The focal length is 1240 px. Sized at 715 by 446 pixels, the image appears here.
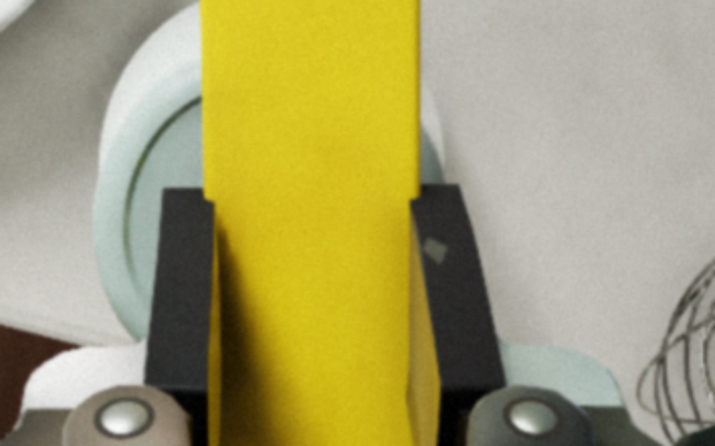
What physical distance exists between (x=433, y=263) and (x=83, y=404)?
0.045m

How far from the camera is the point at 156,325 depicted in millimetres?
132

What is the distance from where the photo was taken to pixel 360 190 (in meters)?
0.152

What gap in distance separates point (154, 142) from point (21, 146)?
13.6 centimetres

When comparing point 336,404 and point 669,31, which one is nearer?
point 336,404

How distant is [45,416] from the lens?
4.84 inches

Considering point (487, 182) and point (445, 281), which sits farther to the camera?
point (487, 182)

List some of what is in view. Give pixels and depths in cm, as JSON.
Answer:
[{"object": "silver whisk", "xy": [703, 360], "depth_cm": 31.3}]

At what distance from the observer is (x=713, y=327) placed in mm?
324

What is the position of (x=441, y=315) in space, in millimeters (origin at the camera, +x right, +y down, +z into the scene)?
(9, 10, 134)

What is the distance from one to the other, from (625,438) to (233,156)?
57mm

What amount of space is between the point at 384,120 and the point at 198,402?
0.148 ft

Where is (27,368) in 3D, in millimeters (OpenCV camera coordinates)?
(-336, 148, 1241)

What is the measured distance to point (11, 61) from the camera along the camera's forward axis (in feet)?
1.029

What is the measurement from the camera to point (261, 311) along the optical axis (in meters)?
0.154

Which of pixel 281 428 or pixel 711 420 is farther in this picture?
pixel 711 420

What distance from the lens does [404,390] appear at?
15.6cm

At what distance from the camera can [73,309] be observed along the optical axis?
0.324m
